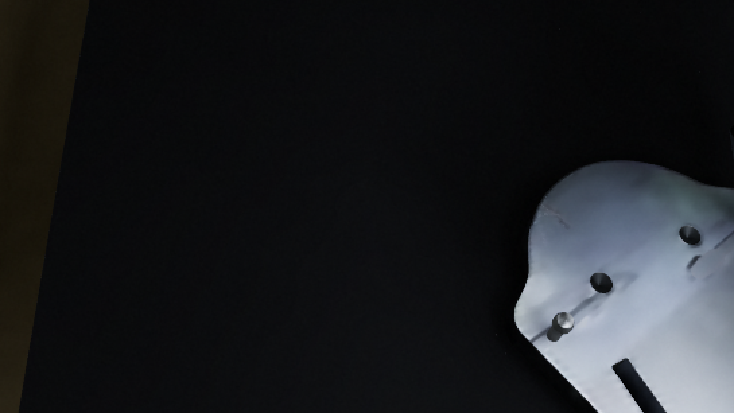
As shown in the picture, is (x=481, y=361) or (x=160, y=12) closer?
(x=481, y=361)

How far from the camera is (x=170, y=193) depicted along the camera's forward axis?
0.442 metres

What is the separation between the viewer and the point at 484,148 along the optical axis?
18.69 inches

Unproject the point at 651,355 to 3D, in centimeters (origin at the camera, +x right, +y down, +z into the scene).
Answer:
(15.6, 8.2, 38.5)

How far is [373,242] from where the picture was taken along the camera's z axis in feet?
1.421

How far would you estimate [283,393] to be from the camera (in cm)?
38.4

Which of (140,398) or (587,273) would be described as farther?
(587,273)

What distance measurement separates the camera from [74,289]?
40.7 cm

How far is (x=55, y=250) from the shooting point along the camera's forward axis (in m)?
0.418

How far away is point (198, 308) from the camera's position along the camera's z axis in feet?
1.329

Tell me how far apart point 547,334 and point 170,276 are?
21.4 cm

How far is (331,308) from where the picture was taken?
0.410 metres

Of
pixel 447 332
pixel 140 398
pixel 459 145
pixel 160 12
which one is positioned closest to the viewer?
pixel 140 398

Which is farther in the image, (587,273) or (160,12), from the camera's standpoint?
(160,12)

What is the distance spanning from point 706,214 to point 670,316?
0.259 feet

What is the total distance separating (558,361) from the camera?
38.1 cm

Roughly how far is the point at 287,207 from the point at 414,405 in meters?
0.142

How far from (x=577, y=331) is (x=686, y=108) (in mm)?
214

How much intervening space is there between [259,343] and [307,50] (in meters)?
0.219

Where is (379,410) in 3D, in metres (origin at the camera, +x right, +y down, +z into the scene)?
(0.007, 0.109, 0.382)

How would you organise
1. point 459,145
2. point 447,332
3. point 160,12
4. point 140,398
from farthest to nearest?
point 160,12, point 459,145, point 447,332, point 140,398

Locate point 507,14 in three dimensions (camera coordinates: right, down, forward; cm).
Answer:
(10.8, -14.8, 54.2)

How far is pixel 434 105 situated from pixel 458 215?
0.088 meters
